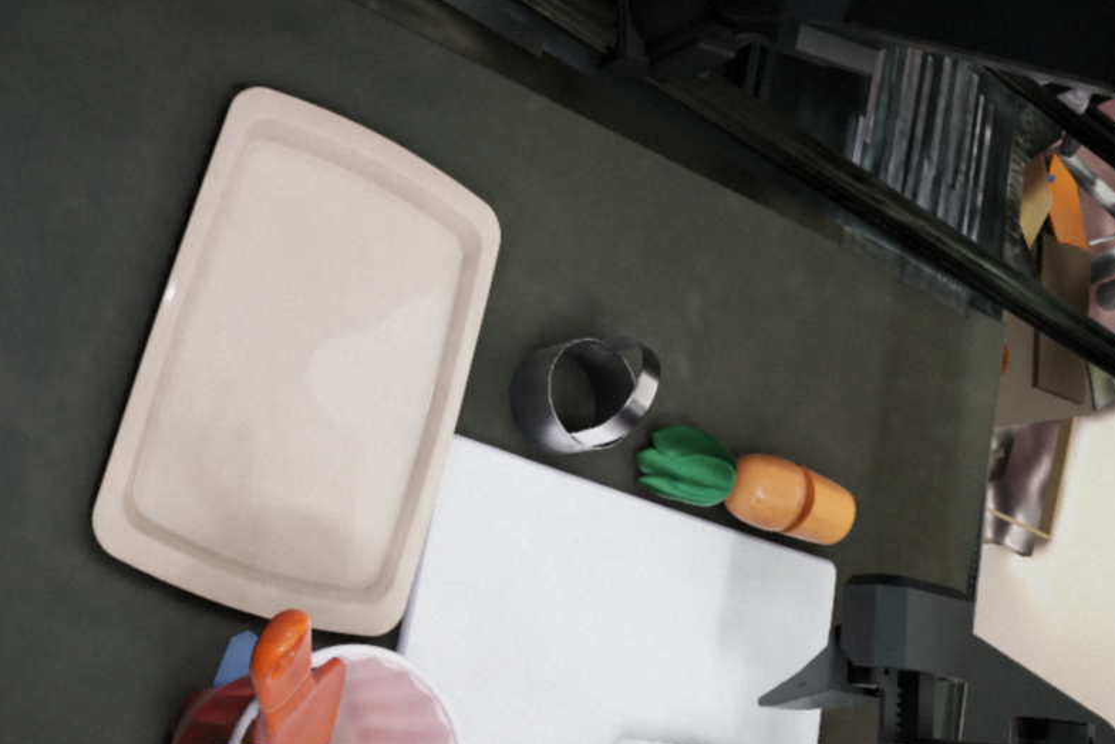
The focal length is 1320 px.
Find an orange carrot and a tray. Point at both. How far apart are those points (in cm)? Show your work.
Orange carrot: pixel (777, 480), depth ≈ 70.7 cm
Tray: pixel (305, 298), depth ≈ 59.6 cm
Gap in the image plane ≈ 25.1 cm
Depth gap = 70.7 − 59.6 = 11.1 cm
Total distance = √(gap in the image plane² + depth gap²) = √(25.1² + 11.1²) = 27.4 cm
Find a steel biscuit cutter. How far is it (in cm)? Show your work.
Pixel: (615, 386)
Edges: (578, 340), (594, 449)
Apparent span = √((594 − 578)² + (449 − 340)²) = 110 px
True span ≈ 5.6 cm
Depth = focal length × true span ÷ apparent span = 1320 × 5.6 ÷ 110 = 67.2 cm
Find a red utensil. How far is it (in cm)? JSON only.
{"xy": [273, 666], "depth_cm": 38.2}
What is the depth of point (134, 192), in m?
0.560
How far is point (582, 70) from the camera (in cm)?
72.0
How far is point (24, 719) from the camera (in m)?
0.504
